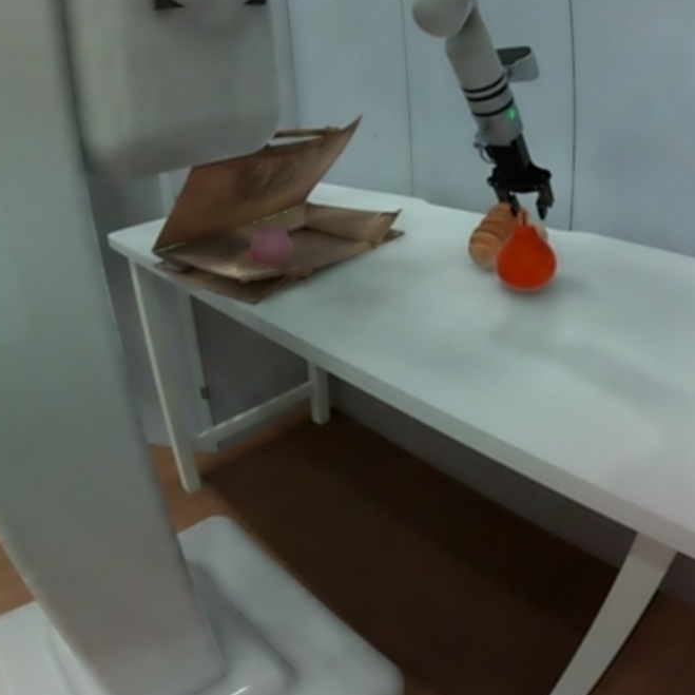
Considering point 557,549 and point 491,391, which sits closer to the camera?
point 491,391

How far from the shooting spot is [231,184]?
0.774 metres

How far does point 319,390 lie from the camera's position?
5.330 ft

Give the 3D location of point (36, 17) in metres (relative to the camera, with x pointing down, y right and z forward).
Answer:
(-0.204, -0.191, 0.248)

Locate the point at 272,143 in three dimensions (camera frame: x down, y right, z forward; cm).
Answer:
(-53.7, -19.2, 133.8)

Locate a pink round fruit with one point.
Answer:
(275,246)

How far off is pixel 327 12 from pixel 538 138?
62.7cm

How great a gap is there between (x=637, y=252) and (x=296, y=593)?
776 mm

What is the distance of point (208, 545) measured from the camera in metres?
0.879

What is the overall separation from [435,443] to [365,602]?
0.498m

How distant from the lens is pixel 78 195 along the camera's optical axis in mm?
315

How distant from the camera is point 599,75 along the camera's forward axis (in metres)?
0.764

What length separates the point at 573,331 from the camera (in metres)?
0.592

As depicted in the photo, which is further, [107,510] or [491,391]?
[491,391]

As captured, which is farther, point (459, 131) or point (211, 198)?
point (459, 131)

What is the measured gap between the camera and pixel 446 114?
3.389 ft

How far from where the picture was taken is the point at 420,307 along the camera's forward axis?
67.5 centimetres

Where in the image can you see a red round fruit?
(516, 262)

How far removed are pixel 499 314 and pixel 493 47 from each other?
12.43 inches
